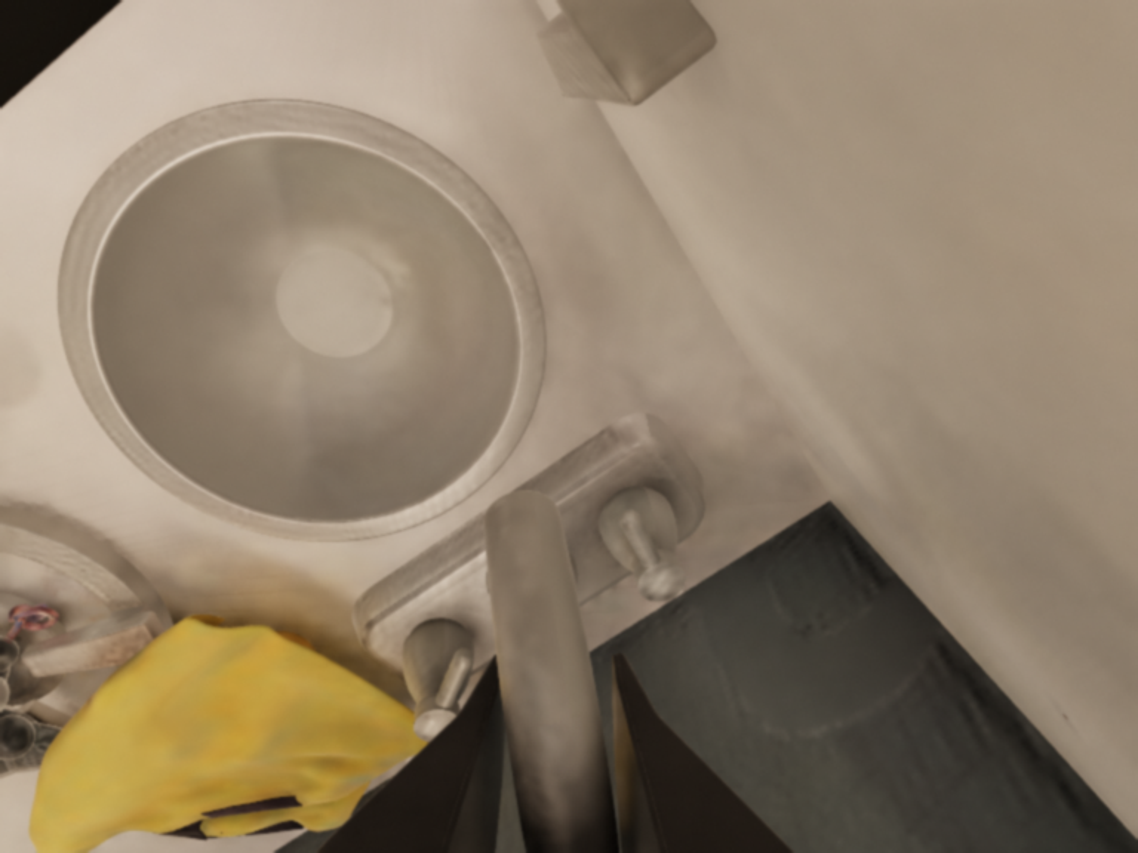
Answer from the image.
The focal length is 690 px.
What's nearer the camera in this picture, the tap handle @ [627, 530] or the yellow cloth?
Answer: the tap handle
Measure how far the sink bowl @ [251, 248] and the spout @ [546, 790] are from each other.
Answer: around 23.5 centimeters
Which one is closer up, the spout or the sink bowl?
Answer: the spout
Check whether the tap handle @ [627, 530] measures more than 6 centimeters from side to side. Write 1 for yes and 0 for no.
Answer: 0
